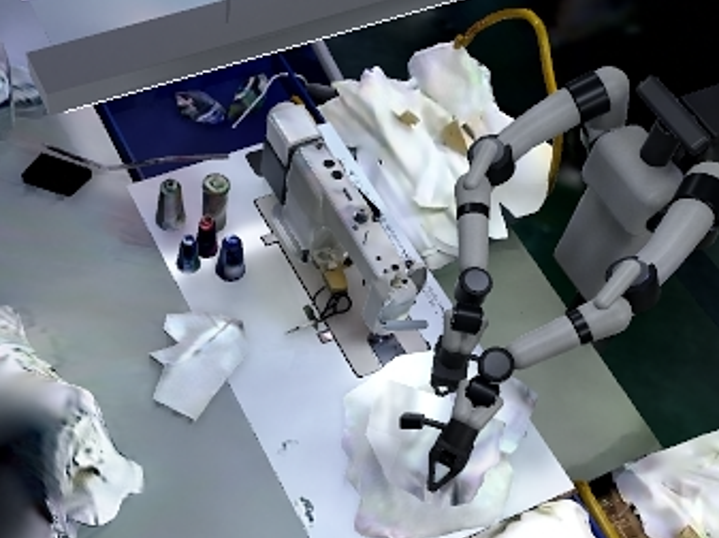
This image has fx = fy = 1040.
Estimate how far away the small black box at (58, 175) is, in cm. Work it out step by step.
Real size ~ 13.4 cm
Endpoints: (29, 166), (85, 184)
Apparent size = sqrt((85 - 29)**2 + (184 - 166)**2) = 59 px
Depth = focal length * real size / apparent size = 1040 * 13.4 / 59 = 236.2 cm
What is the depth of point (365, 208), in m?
2.140
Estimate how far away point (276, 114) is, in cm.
225.9
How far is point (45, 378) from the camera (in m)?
2.053
